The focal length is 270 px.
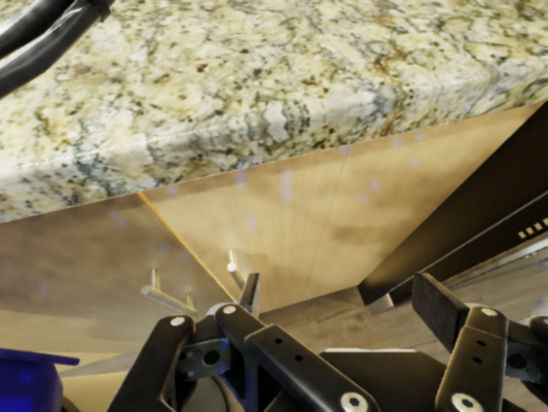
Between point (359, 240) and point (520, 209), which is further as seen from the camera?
point (359, 240)

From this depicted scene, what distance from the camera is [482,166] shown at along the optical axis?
13.81 inches

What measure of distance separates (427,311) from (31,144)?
0.225 m

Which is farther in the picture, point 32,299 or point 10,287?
point 32,299

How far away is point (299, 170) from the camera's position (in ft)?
0.801

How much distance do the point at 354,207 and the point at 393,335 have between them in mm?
778

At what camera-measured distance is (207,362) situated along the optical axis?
99 mm

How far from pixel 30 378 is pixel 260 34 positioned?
13.29 inches

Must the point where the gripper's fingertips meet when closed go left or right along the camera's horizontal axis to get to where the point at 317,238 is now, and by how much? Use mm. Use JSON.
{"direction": "right", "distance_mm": 31}

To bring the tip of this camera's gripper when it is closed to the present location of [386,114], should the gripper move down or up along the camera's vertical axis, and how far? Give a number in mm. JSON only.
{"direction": "up", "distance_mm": 102}

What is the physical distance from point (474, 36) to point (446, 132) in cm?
8.5

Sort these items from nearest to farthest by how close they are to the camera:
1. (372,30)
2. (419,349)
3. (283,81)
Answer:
(283,81) < (372,30) < (419,349)

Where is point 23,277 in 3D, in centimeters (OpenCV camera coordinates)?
(-25.5, 7.3, 28.2)

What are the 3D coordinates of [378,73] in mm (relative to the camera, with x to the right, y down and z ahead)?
(67, -84, 170)

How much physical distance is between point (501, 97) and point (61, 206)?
11.79 inches

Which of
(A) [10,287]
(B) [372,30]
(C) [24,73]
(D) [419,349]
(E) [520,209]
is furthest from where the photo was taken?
(D) [419,349]

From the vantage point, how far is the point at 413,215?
43.6cm

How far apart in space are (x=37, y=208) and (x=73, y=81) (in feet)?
0.269

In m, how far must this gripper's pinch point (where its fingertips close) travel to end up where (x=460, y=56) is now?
0.170

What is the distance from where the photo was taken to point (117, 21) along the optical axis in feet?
0.688

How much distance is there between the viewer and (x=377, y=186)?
0.313m

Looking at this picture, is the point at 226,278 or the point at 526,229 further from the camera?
the point at 226,278

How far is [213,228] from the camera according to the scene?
0.296 meters

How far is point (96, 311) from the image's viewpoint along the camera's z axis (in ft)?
1.416

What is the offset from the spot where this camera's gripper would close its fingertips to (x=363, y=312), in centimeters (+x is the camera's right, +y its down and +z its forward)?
(28.5, 33.6, 78.7)

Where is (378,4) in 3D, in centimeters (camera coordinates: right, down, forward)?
(8.4, -16.0, 21.2)

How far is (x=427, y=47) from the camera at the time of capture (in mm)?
182
